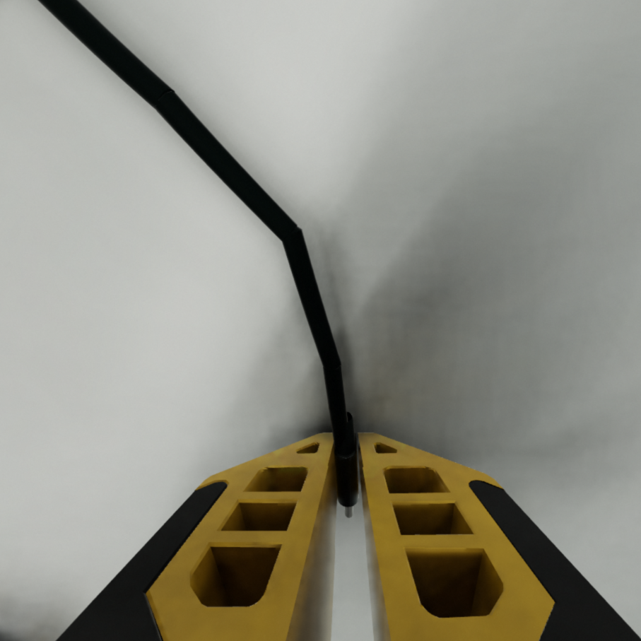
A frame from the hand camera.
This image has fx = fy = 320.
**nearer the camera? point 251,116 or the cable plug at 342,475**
point 251,116

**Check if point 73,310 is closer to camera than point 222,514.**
No.

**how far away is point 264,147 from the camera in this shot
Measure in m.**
0.063

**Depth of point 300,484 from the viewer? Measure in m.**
0.073

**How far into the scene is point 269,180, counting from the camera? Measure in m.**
0.065

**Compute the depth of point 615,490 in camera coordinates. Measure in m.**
0.088

